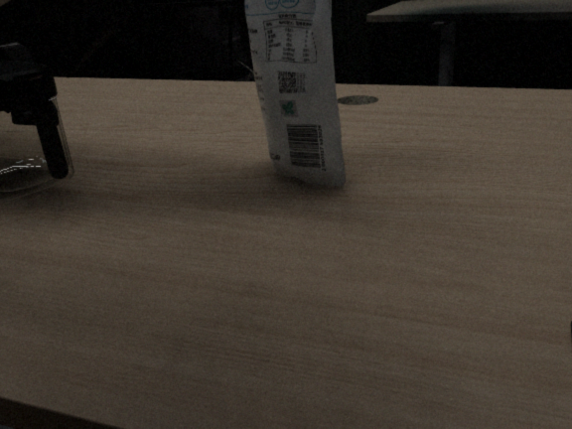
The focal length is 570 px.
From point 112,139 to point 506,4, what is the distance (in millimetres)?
1551

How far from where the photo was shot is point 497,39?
204.3 cm

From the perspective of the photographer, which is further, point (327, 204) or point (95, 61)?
point (95, 61)

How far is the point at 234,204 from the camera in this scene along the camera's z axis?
15.56 inches

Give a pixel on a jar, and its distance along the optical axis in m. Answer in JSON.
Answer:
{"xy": [19, 152], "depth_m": 0.424}

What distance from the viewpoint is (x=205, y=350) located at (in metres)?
0.25

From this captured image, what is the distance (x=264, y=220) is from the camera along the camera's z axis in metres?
0.37

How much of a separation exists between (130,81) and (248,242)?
59.3cm

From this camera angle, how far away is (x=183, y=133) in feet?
1.88

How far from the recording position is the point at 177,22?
1863mm

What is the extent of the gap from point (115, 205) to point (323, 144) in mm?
152

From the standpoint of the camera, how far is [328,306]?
0.887ft

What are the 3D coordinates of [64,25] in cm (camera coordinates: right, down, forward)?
(-16.4, -14.1, 43.6)

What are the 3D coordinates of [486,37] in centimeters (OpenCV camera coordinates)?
(73.6, -65.3, 205.9)

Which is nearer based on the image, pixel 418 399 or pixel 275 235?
pixel 418 399

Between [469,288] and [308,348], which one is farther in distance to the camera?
[469,288]

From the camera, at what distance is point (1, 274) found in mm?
325

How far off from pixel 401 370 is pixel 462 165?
0.25 metres
